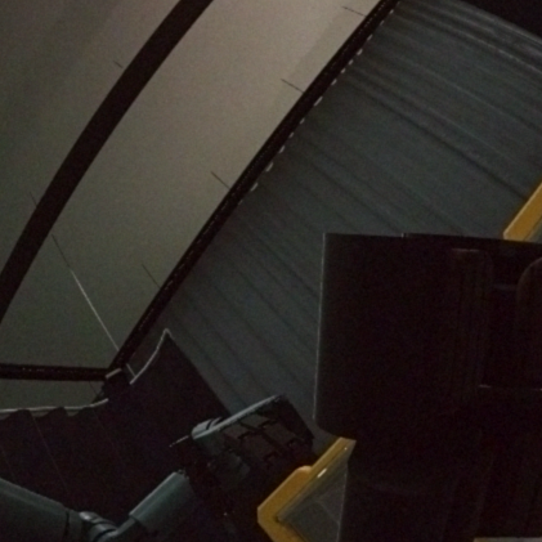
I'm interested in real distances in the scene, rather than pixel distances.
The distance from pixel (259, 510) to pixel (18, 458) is one hundred sixty-two centimetres.
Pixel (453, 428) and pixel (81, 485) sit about one hundred ninety-six centimetres from each other.
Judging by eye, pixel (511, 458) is six centimetres from the camera.
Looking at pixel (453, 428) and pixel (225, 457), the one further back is pixel (225, 457).
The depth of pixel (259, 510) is forty centimetres.
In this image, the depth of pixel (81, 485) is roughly one hundred sixty-eight centimetres.
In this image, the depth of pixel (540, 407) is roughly six centimetres.
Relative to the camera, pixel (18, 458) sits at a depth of one hundred sixty-one centimetres.
